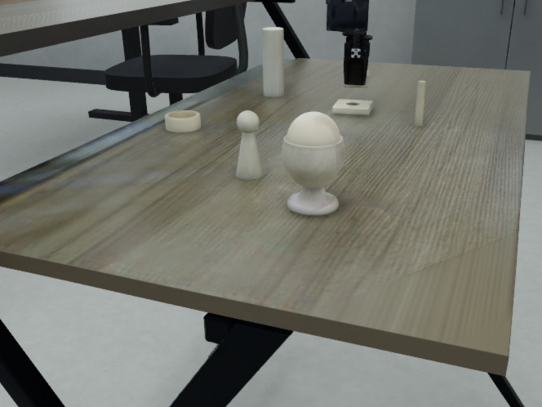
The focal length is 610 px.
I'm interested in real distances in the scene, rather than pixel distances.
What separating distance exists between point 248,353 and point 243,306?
34mm

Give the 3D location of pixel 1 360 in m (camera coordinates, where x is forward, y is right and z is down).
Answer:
(0.443, -0.195, 0.114)

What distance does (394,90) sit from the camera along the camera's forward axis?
877 millimetres

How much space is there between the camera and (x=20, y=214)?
490 millimetres

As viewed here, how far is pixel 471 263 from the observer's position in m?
0.402

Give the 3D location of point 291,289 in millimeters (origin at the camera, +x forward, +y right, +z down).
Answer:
(376, 13, 53)

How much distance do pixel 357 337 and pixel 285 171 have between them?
0.839ft

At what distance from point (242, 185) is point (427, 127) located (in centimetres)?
27.1

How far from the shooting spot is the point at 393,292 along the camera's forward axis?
371 mm

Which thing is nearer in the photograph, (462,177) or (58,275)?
(58,275)

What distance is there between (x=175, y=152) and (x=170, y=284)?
10.53 inches

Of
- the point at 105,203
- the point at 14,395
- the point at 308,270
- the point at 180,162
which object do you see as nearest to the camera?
the point at 308,270

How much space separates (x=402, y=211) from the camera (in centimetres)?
48.3

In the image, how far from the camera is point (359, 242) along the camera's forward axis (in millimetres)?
434

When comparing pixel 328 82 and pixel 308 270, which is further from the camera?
pixel 328 82

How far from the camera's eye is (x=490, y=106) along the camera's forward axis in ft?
2.571

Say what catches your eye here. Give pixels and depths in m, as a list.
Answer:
- light wooden ring (185, 123): 0.692 m
- small thin wooden dowel (423, 84): 0.687 m
- wooden egg cup (319, 161): 0.455 m
- tall thick wooden cylinder (272, 52): 0.826 m

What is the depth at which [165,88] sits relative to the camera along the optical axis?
2.202 meters
